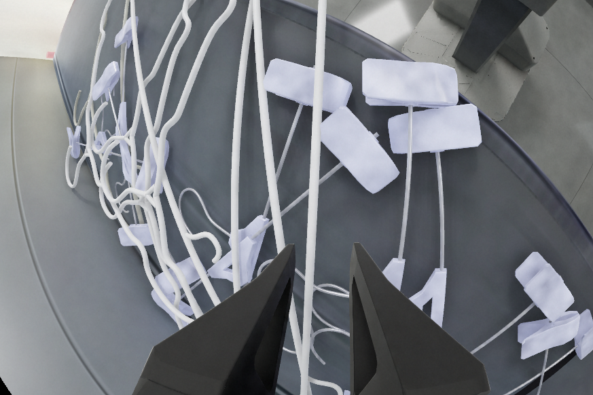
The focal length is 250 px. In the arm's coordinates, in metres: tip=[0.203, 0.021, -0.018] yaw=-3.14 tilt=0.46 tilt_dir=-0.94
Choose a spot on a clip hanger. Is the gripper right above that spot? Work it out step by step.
Clip hanger: pixel (421, 89)
Where the gripper would land: (348, 221)
Error right in the image ≈ 0.038 m
Error up in the image ≈ 0.079 m
Image right, in the arm's axes = (cos(yaw), sin(yaw)) = (cos(-3.14), sin(-3.14)) = (-1.000, -0.002)
Image up, in the arm's axes = (-sin(yaw), cos(yaw)) = (0.002, -1.000)
Move = error right * image right + error up * image up = 0.038 * (-1.000, -0.002) + 0.079 * (0.002, -1.000) = (-0.038, -0.079) m
Goal = tip + move = (0.203, 0.021) + (-0.038, -0.079) = (0.165, -0.058) m
Length of the move = sqrt((-0.038)^2 + (-0.079)^2) = 0.088 m
Lined up (within 0.02 m)? 0.088 >= 0.02, so no
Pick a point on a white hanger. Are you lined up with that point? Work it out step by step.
White hanger: pixel (276, 213)
Where the gripper would land: (348, 221)
Error right in the image ≈ -0.037 m
Error up in the image ≈ 0.008 m
Image right, in the arm's axes = (cos(yaw), sin(yaw)) = (cos(-3.14), sin(-3.14)) = (-1.000, -0.002)
Image up, in the arm's axes = (-sin(yaw), cos(yaw)) = (0.002, -1.000)
Move = error right * image right + error up * image up = -0.037 * (-1.000, -0.002) + 0.008 * (0.002, -1.000) = (0.037, -0.008) m
Goal = tip + move = (0.203, 0.021) + (0.037, -0.008) = (0.240, 0.013) m
Length of the move = sqrt(0.037^2 + (-0.008)^2) = 0.038 m
Lined up (within 0.02 m)? 0.038 >= 0.02, so no
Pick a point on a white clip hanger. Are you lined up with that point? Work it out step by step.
White clip hanger: pixel (458, 134)
Where the gripper would land: (348, 221)
Error right in the image ≈ 0.058 m
Error up in the image ≈ 0.058 m
Image right, in the arm's axes = (cos(yaw), sin(yaw)) = (cos(-3.14), sin(-3.14)) = (-1.000, -0.002)
Image up, in the arm's axes = (-sin(yaw), cos(yaw)) = (0.002, -1.000)
Move = error right * image right + error up * image up = 0.058 * (-1.000, -0.002) + 0.058 * (0.002, -1.000) = (-0.058, -0.058) m
Goal = tip + move = (0.203, 0.021) + (-0.058, -0.058) = (0.145, -0.037) m
Length of the move = sqrt((-0.058)^2 + (-0.058)^2) = 0.082 m
Lined up (within 0.02 m)? 0.082 >= 0.02, so no
